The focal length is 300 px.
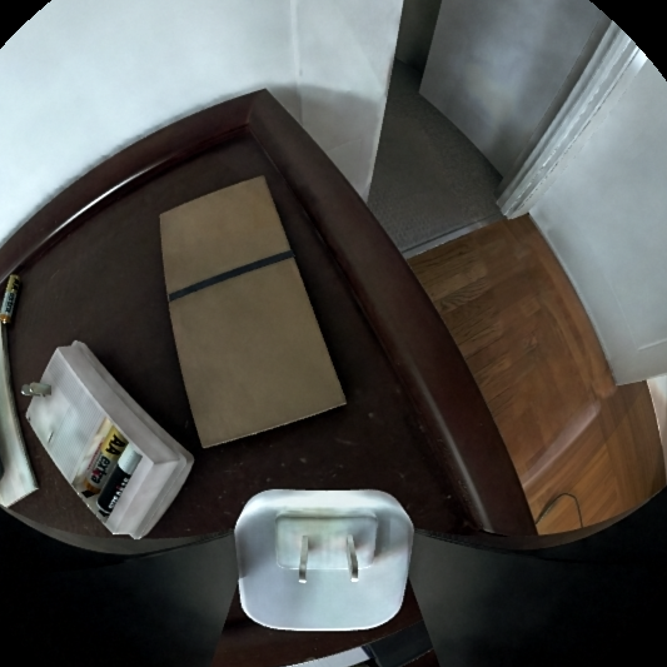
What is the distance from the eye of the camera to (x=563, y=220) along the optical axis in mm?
865

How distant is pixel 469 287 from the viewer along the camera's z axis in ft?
3.054

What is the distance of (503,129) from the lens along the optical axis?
899mm

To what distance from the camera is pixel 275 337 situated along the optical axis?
15.4 cm

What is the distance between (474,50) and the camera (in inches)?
29.08

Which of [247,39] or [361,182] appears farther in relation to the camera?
[361,182]

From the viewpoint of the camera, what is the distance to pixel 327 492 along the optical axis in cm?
9.1

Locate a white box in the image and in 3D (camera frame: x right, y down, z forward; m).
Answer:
[79, 394], at (-0.144, 0.035, 0.122)

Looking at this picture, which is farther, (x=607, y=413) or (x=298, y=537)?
(x=607, y=413)

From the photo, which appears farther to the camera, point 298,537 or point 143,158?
point 143,158

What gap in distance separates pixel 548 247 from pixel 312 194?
50.30 inches

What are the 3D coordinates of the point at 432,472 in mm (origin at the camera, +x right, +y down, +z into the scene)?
(60, 83, 158)

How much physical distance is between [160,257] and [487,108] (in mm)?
1415

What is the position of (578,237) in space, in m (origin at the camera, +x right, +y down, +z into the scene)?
(0.952, -0.371, 0.828)

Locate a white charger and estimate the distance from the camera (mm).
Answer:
(312, 571), 74 mm

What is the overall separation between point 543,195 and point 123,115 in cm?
132.5

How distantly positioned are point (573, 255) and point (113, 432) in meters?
1.382

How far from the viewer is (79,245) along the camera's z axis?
0.631 feet

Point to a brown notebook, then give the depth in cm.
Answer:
(247, 364), 15.0 cm

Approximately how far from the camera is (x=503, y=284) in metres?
0.941
